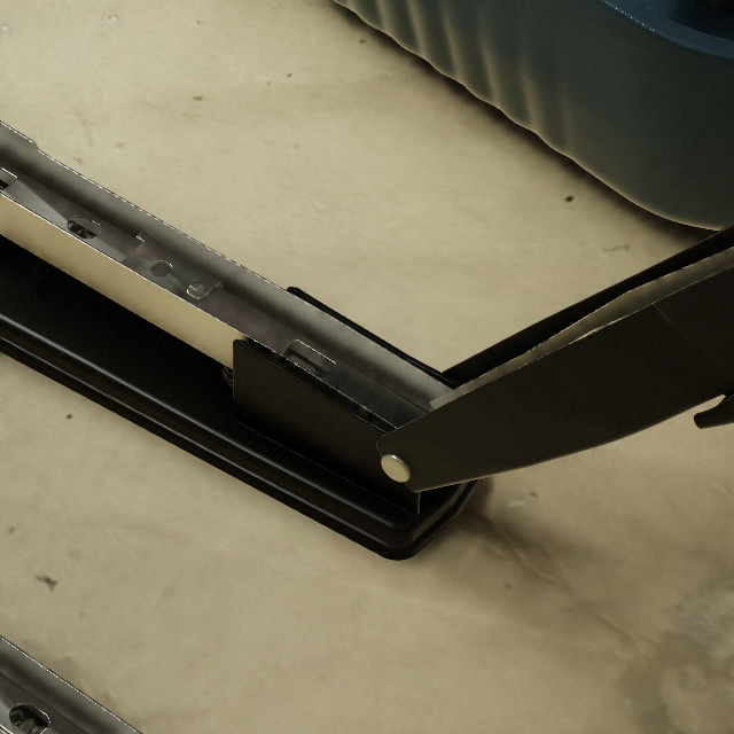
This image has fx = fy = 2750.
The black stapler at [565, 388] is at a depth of 48.9cm.
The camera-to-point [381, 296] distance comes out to 59.7cm.
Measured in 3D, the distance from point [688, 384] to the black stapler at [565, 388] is 2.8cm.
